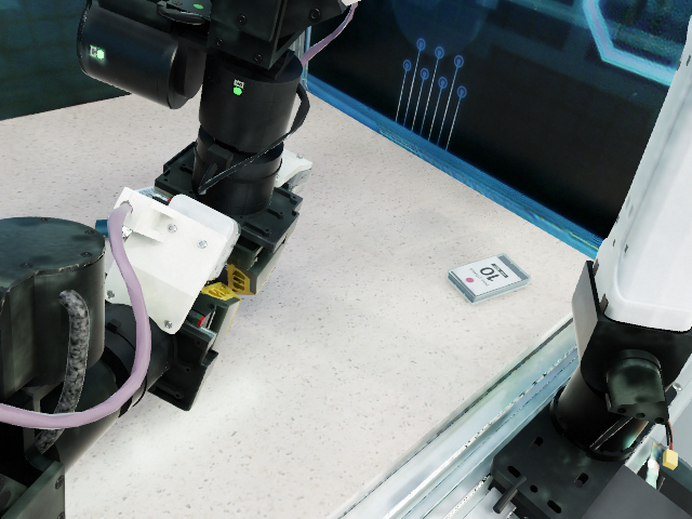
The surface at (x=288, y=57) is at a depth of 33.4 centimetres.
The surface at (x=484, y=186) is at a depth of 85.4 centimetres.
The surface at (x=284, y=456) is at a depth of 43.6 centimetres.
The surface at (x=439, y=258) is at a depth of 65.3 centimetres.
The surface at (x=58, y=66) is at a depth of 78.9 centimetres.
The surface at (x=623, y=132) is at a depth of 67.5 centimetres.
